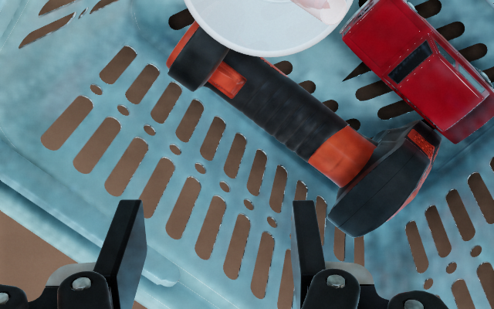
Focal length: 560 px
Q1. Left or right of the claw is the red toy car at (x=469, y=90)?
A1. Right, judging by the image.

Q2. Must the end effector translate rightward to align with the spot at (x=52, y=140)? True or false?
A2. False.

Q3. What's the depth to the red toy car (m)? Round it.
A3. Roughly 0.34m from the viewpoint.

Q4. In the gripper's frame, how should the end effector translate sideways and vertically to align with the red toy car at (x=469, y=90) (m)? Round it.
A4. To center the red toy car at (x=469, y=90) on the tool axis, the gripper moves 0.15m to the right and 0.02m down.

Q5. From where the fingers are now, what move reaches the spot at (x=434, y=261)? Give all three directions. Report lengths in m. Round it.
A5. Head 0.13m to the right, 0.13m down and 0.15m forward.

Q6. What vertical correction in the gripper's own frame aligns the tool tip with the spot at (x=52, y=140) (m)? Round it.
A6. The gripper's vertical error to the spot at (x=52, y=140), expressed in its own frame, is 0.09m down.

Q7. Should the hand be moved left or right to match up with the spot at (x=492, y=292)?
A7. Right, as far as I can tell.

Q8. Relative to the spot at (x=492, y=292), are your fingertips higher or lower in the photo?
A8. In the photo, the fingertips appear higher than the spot at (x=492, y=292).

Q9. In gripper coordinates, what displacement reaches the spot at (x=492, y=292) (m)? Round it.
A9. In the end effector's own frame, reaching the spot at (x=492, y=292) takes a move of 0.22m to the right, 0.22m down and 0.21m forward.

